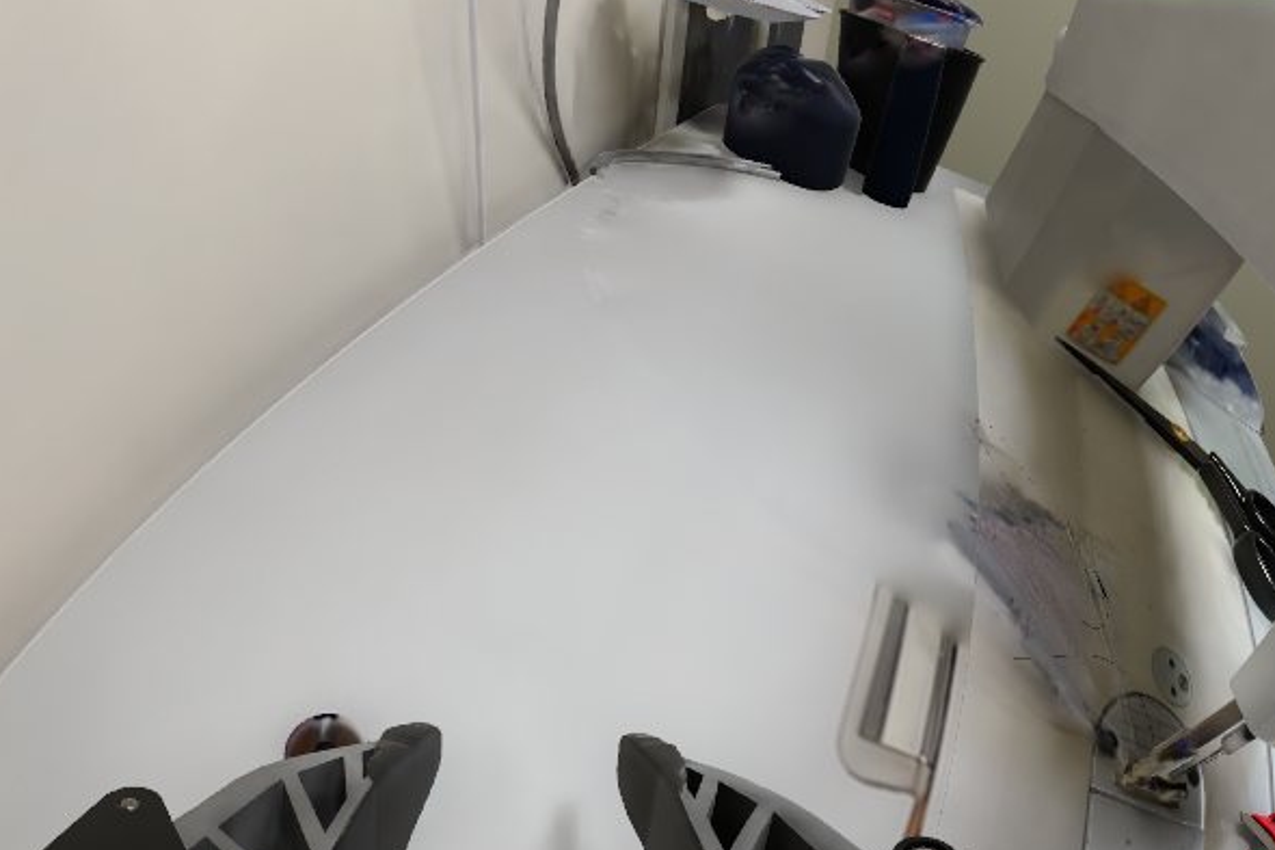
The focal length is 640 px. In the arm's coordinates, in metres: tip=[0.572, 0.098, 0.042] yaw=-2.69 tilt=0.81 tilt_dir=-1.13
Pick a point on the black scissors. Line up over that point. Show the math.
Black scissors: pixel (1260, 539)
Where the gripper would land: (529, 806)
Gap right in the image ≈ 0.360 m
Gap up in the image ≈ 0.082 m
Image right, in the arm's axes = (cos(yaw), sin(yaw)) = (cos(-2.69), sin(-2.69)) = (-0.900, -0.436)
Image up, in the arm's axes = (-sin(yaw), cos(yaw)) = (0.436, -0.900)
Move = gap right · image right + gap up · image up = 0.360 · (-0.900, -0.436) + 0.082 · (0.436, -0.900) = (-0.288, -0.231) m
Target = tip + move = (0.572, 0.098) + (-0.288, -0.231) = (0.284, -0.133) m
Distance to move = √((-0.288)² + (-0.231)²) = 0.369 m
Already lined up (within 0.02 m)? 0.369 ≥ 0.02, so no
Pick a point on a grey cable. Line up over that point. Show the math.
Grey cable: pixel (560, 137)
Where the gripper would land: (529, 806)
Gap right in the image ≈ -0.006 m (measured parallel to the ground, though from here the point appears right of the landing spot)
Gap up in the image ≈ 0.353 m
Image right, in the arm's axes = (cos(yaw), sin(yaw)) = (cos(-2.69), sin(-2.69)) = (-0.900, -0.436)
Image up, in the arm's axes = (-sin(yaw), cos(yaw)) = (0.436, -0.900)
Move = gap right · image right + gap up · image up = -0.006 · (-0.900, -0.436) + 0.353 · (0.436, -0.900) = (0.159, -0.315) m
Target = tip + move = (0.572, 0.098) + (0.159, -0.315) = (0.731, -0.217) m
Distance to move = √(0.159² + (-0.315)²) = 0.353 m
Already lined up (within 0.02 m)? 0.353 ≥ 0.02, so no
